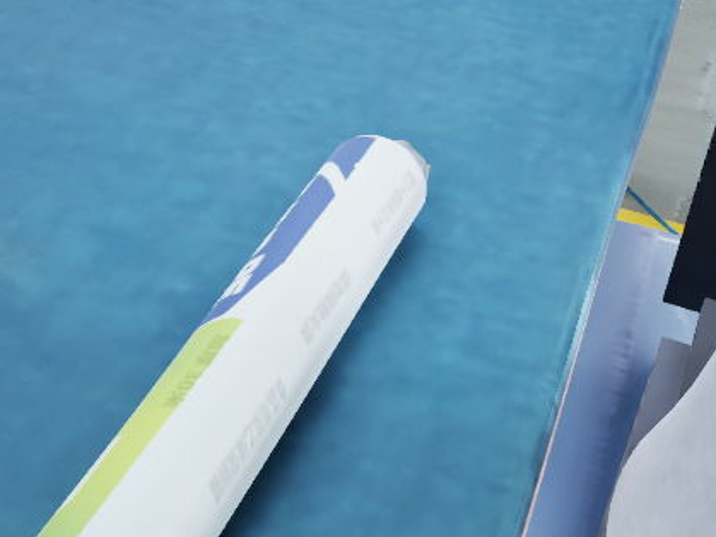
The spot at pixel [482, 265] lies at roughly 37 centimetres from the camera.
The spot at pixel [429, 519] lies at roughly 29 centimetres from the camera.
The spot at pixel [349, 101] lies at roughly 43 centimetres from the camera.
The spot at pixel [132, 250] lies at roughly 37 centimetres from the camera.
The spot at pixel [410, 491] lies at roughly 30 centimetres from the camera.
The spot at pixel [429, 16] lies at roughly 48 centimetres from the camera.
